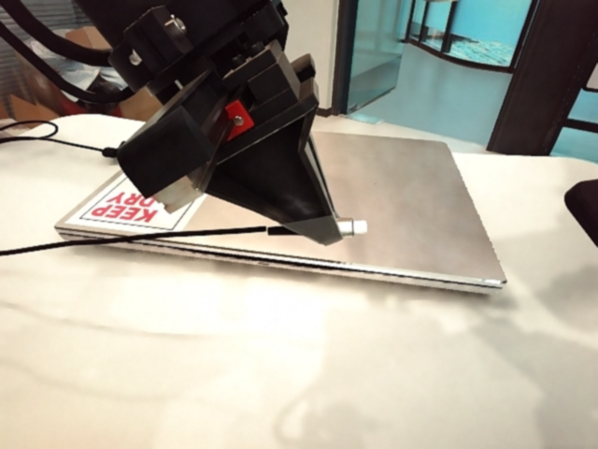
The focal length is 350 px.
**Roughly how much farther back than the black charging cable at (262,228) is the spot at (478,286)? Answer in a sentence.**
Subtracting the depth of the black charging cable at (262,228) from that of the spot at (478,286) gives 5.3 cm.

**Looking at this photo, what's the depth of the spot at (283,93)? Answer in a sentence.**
The spot at (283,93) appears at a camera distance of 10.7 cm.

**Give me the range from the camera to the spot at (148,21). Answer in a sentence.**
Seen from the camera, the spot at (148,21) lies at a depth of 9.1 cm.

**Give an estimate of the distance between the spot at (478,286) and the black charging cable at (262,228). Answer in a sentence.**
The distance of the spot at (478,286) from the black charging cable at (262,228) is about 15.2 cm.

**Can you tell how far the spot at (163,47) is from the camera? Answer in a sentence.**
In this image, the depth of the spot at (163,47) is roughly 9.4 cm.

